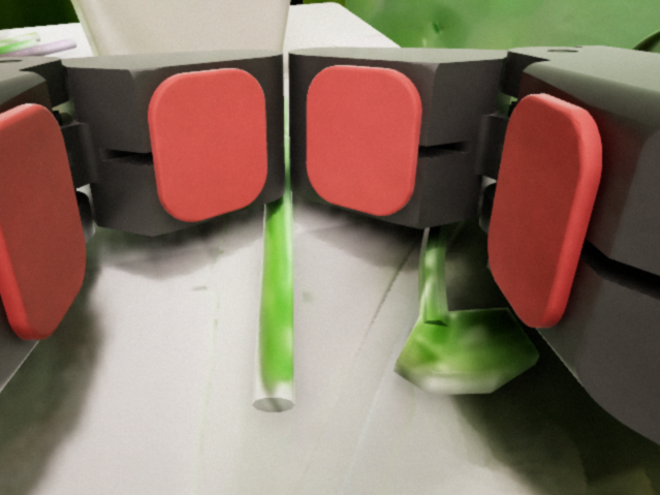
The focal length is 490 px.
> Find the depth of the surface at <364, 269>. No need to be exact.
13 cm
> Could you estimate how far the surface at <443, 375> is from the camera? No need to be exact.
10 cm
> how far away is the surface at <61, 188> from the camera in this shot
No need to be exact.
8 cm
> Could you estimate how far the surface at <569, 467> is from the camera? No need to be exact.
9 cm
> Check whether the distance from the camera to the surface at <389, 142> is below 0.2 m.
Yep
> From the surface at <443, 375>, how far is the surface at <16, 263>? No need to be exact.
8 cm
